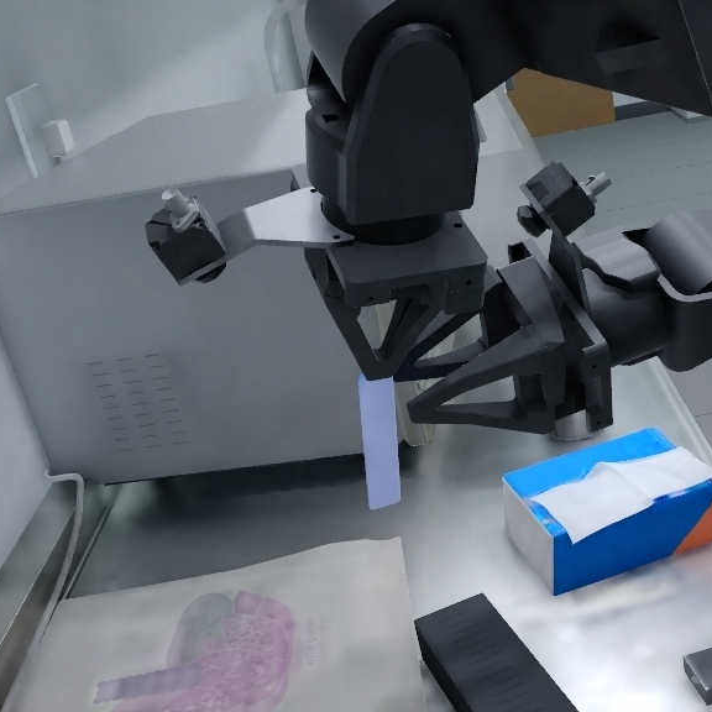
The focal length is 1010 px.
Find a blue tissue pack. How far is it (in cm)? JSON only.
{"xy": [619, 502], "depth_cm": 72.0}
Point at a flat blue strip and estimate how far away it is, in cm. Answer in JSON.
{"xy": [380, 462], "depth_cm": 57.4}
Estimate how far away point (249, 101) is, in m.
1.208
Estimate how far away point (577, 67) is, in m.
0.378
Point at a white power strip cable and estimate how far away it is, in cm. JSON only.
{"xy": [33, 648], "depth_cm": 76.3}
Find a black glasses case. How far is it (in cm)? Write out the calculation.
Pixel: (474, 643)
Endpoints: (450, 703), (524, 643)
Size in the image = √((524 - 450)² + (703 - 643)²) = 95 px
Actual size ≈ 6.0 cm
Depth = focal length · actual size / size in the image = 1010 · 6.0 / 95 = 63.8 cm
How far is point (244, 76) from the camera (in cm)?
231.8
